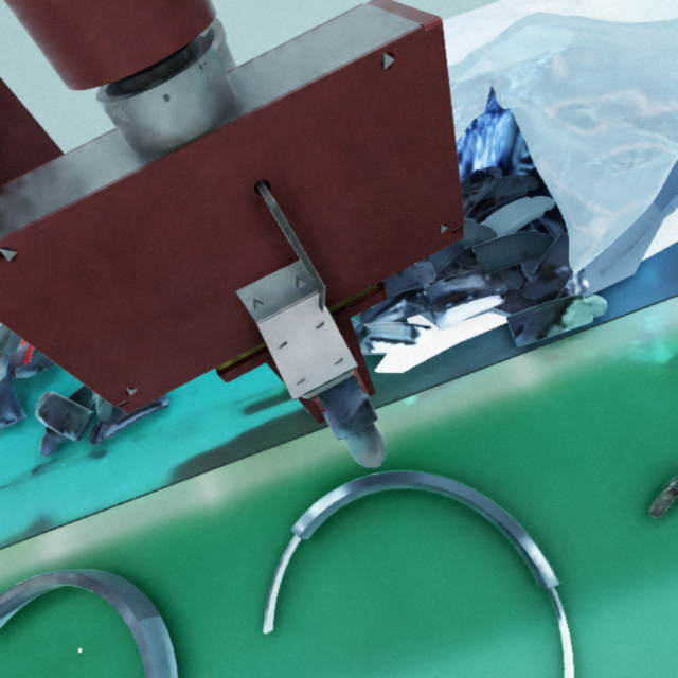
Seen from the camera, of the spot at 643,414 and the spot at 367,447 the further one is the spot at 643,414.
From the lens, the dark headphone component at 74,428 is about 37 centimeters away.
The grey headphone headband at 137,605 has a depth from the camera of 30 centimeters.
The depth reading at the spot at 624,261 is 36 centimeters.
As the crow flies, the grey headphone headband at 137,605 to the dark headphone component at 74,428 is 15 centimeters.
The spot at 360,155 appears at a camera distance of 15 centimeters.
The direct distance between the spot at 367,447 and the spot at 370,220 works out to 13 centimeters.
